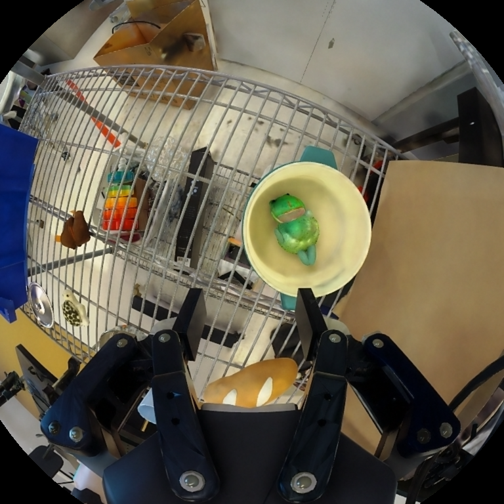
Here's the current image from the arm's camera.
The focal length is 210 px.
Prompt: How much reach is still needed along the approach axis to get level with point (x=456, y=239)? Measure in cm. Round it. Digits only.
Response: 3

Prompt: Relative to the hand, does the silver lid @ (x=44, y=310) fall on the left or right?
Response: left

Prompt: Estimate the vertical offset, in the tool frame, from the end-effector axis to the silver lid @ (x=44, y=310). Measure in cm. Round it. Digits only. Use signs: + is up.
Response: -12

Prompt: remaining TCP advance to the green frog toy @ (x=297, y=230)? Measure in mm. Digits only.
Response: 94

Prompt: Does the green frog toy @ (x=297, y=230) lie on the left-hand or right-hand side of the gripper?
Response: right

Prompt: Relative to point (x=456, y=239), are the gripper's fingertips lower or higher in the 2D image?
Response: lower

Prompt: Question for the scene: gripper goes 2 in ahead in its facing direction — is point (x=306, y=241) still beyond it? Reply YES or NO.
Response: YES

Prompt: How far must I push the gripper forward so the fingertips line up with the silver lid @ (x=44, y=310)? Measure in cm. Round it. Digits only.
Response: 8

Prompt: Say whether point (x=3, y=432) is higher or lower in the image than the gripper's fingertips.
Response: lower

